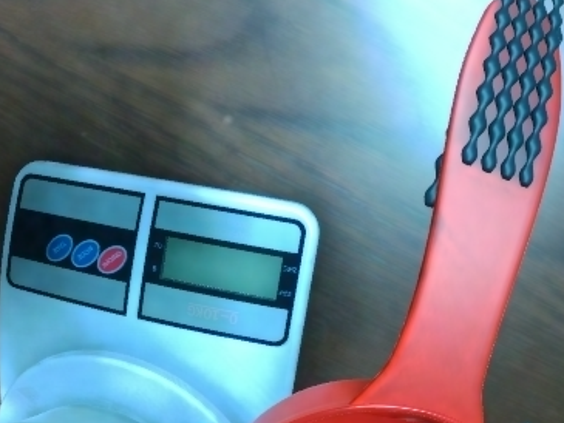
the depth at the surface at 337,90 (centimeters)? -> 21.7 centimeters from the camera.
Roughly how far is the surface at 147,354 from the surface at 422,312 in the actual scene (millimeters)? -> About 162 millimeters apart.
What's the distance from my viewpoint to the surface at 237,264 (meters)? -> Approximately 0.209 meters.
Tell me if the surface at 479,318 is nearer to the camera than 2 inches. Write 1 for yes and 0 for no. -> 0
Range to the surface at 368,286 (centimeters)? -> Maybe 22.0 centimeters.
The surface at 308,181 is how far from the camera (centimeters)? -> Looks like 22.0 centimeters.
